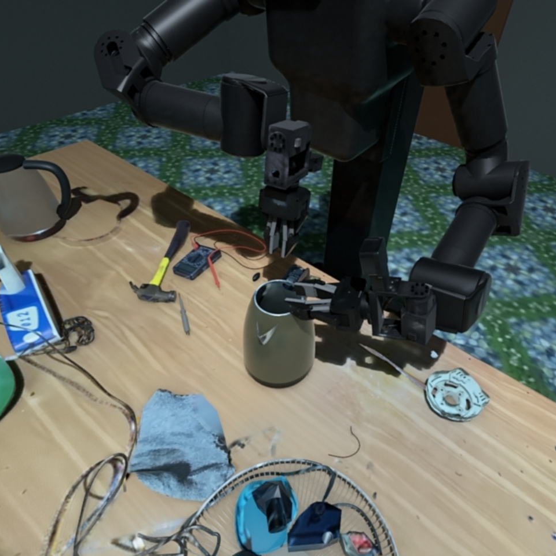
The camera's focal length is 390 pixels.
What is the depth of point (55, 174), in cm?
102.3
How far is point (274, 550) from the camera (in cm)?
58.3
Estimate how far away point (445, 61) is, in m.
0.574
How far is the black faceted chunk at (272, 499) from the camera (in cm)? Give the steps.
Real size ≈ 7.7 cm
Opposite edges: (264, 482), (285, 528)
Size in the image = √((285 − 264)² + (528 − 482)²) = 51 px
Distance from the camera = focal length × real size ÷ size in the image = 390 × 7.7 ÷ 51 = 58.9 cm
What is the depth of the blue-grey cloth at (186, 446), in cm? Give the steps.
Real size ≈ 19.2 cm
Opposite edges: (174, 497), (200, 394)
Size in the image = √((200 − 174)² + (497 − 394)²) = 106 px
Distance from the camera = focal length × real size ÷ size in the image = 390 × 19.2 ÷ 106 = 70.6 cm
